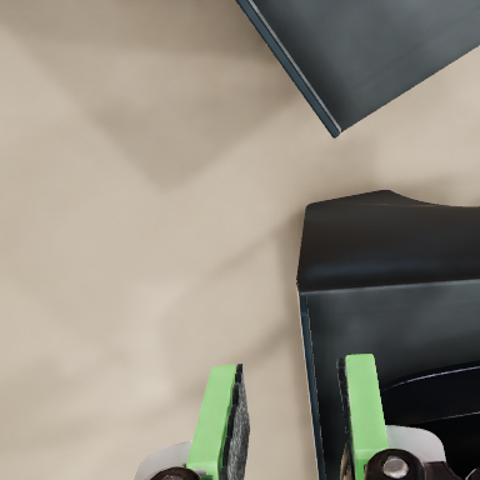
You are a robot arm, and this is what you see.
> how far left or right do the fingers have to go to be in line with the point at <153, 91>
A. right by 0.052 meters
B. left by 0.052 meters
B.
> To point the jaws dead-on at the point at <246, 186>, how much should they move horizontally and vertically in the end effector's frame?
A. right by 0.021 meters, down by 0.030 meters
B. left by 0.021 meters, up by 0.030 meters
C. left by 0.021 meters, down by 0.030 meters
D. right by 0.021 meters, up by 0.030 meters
B.
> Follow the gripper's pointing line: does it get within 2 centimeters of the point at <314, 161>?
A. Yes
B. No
B.
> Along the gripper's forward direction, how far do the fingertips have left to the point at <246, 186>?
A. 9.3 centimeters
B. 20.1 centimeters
A.
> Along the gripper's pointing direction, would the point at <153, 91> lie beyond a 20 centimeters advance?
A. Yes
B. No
B.
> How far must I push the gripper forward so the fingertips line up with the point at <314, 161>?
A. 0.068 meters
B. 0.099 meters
B.
